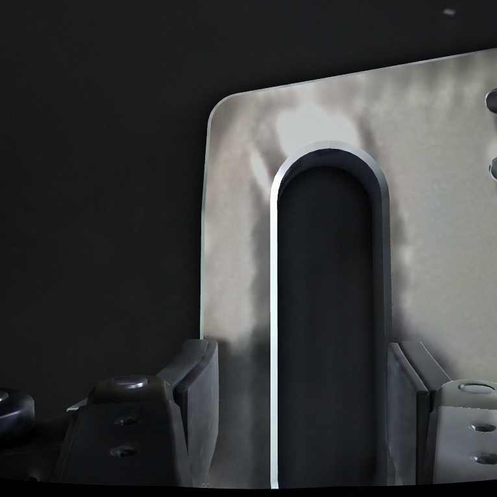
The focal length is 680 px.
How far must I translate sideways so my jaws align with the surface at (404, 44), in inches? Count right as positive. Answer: +1.1
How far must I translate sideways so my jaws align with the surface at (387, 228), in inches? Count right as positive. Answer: +0.8
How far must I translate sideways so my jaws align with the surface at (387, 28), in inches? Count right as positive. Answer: +0.9
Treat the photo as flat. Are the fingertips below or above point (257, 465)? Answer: above
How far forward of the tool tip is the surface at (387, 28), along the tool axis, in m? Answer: 0.050
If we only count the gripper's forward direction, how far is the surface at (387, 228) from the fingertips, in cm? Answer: 1.9
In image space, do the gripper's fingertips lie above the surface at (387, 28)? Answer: no
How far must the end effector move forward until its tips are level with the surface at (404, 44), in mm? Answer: 49
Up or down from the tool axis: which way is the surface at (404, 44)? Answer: up
